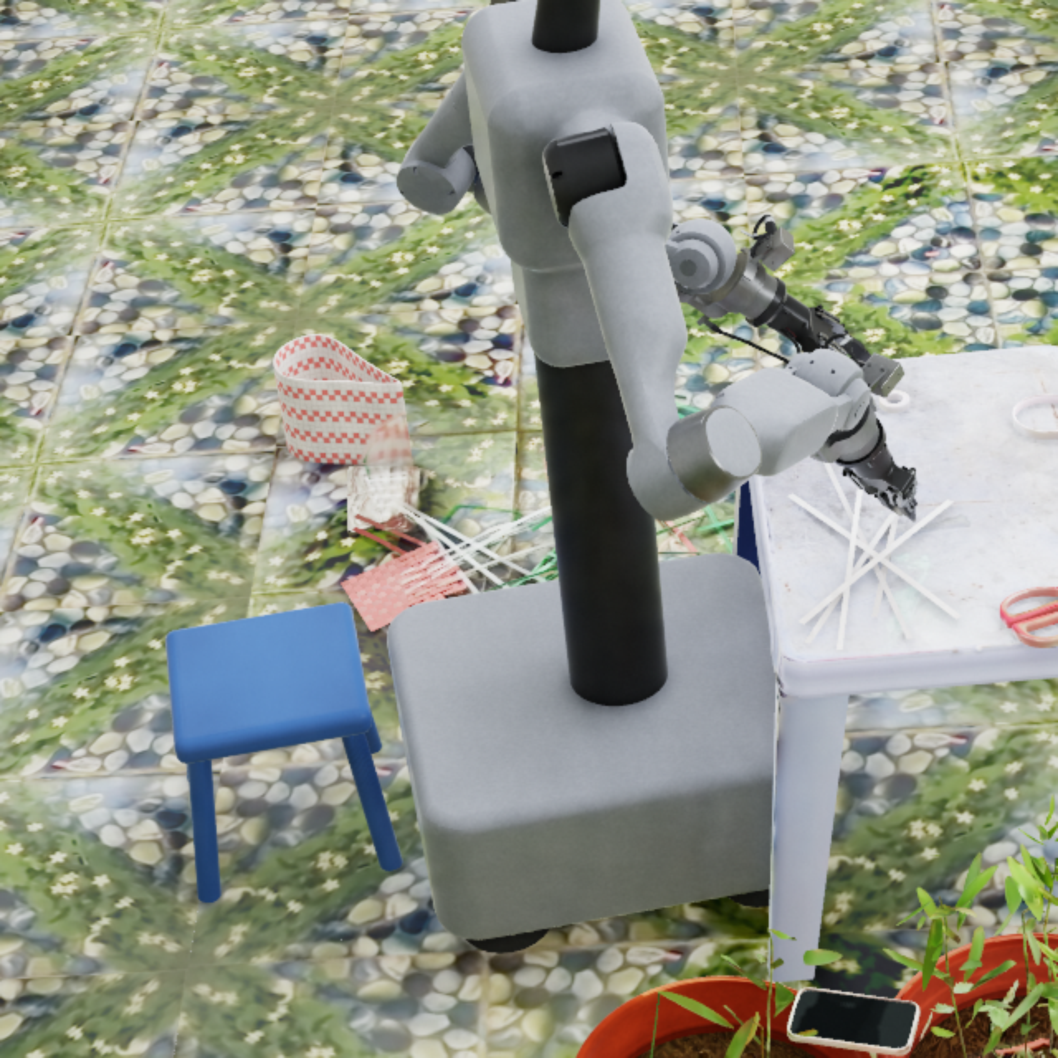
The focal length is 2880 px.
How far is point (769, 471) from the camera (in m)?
3.111
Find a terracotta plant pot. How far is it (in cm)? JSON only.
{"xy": [954, 1024], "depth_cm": 332.0}
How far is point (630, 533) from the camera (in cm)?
357.7
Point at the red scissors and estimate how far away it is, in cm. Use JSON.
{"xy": [1035, 619], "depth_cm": 340.2}
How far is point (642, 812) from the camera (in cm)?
360.4
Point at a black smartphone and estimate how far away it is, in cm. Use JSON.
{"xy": [880, 1025], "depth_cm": 321.9}
